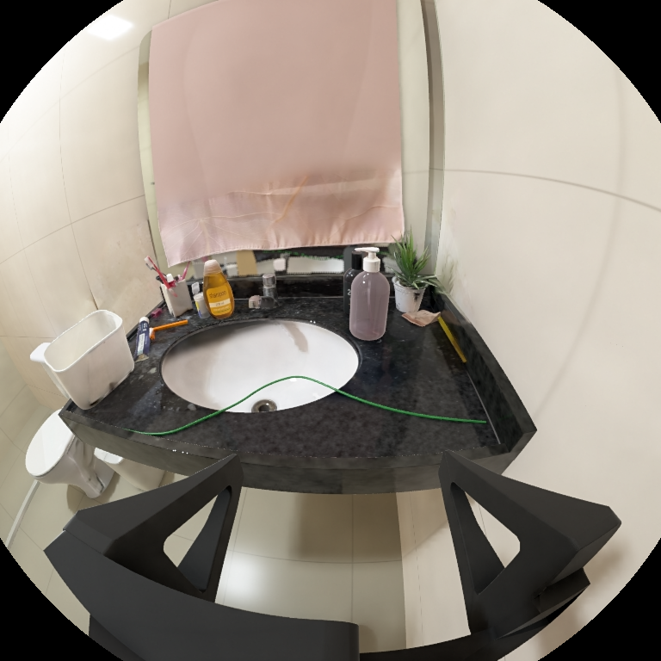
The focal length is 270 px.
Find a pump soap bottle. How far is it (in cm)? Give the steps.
Location: (361, 322)
Edges: (350, 304), (388, 306)
Apparent span = √((388 - 350)² + (306 - 304)²) = 38 px
True span ≈ 7.1 cm
Depth = focal length × true span / apparent span = 270 × 7.1 / 38 = 50.4 cm
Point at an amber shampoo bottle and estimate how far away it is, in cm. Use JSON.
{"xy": [224, 302], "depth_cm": 58.8}
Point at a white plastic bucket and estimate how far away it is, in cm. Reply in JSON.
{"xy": [87, 345], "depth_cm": 40.0}
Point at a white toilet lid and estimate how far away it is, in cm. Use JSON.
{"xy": [56, 448], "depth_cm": 67.3}
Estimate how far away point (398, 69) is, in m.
0.375
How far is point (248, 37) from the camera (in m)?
0.325
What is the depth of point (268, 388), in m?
0.620
